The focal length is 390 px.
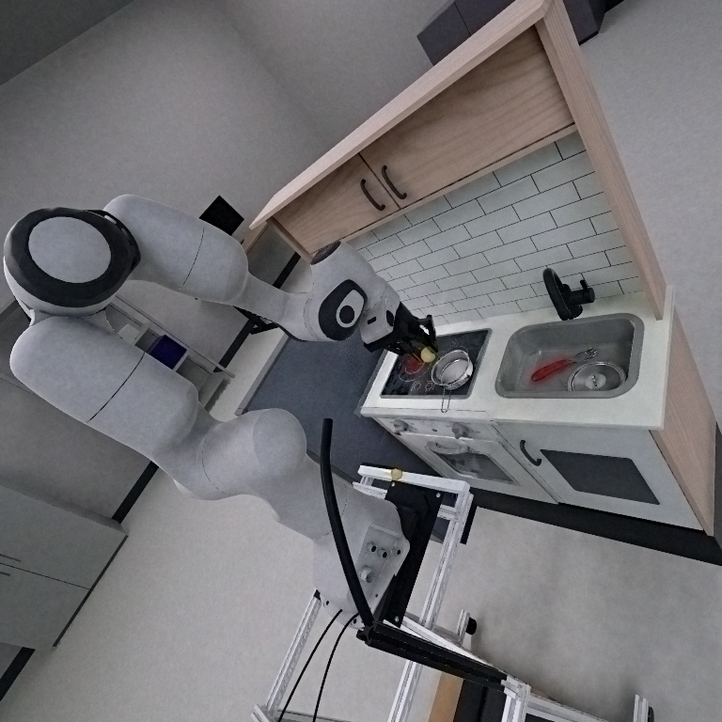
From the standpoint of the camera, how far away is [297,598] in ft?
5.624

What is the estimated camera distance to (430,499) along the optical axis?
0.757 meters

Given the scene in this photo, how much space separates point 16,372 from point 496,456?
2.873 ft

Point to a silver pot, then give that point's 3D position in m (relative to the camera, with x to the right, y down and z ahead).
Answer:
(442, 375), at (0.192, 0.034, 0.917)

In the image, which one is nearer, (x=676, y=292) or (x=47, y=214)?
(x=47, y=214)

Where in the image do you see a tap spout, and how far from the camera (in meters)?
(547, 274), 0.675 meters

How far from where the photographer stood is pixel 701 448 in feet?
2.564

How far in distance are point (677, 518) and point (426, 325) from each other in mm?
648

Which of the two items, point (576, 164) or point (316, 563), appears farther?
point (316, 563)

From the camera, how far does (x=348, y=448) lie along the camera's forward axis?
1.193 meters

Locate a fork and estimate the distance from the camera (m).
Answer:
(582, 357), 0.778 m

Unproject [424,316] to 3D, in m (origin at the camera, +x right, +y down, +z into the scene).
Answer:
(0.171, -0.120, 1.048)

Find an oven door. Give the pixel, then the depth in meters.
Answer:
[447, 451], 0.972 meters

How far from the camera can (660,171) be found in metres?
1.816

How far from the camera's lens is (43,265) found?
1.239ft

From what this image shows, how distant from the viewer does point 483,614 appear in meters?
1.191

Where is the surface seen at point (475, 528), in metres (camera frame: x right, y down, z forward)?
(0.402, 0.591, 1.371)

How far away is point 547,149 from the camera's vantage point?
0.578 metres

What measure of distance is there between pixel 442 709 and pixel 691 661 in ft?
1.986

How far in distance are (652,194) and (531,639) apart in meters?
1.877

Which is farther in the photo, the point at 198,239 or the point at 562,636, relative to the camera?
the point at 562,636
